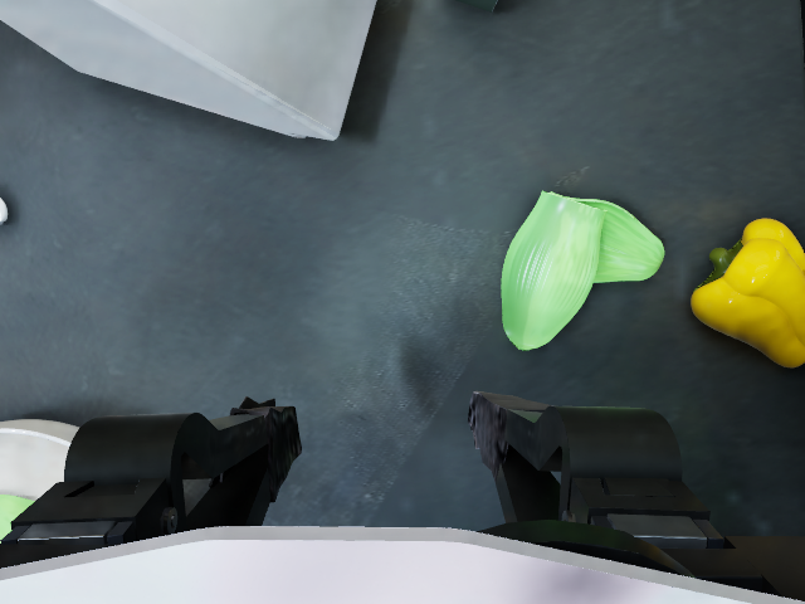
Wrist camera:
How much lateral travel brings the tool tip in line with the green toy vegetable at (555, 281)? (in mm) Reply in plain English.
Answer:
I'd say 66 millimetres to the right.
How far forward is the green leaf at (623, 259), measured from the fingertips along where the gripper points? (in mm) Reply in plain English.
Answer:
Something like 67 millimetres.
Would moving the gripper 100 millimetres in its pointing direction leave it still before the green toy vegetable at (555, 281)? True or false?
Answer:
False.
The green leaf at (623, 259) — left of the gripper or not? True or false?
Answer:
False.
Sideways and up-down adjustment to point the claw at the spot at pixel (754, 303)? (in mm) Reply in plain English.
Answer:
The move is 141 millimetres to the right and 29 millimetres up.
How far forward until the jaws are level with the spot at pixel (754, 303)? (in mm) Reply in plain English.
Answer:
About 49 millimetres along the axis.
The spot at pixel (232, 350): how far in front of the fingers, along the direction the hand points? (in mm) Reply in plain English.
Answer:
About 63 millimetres along the axis.
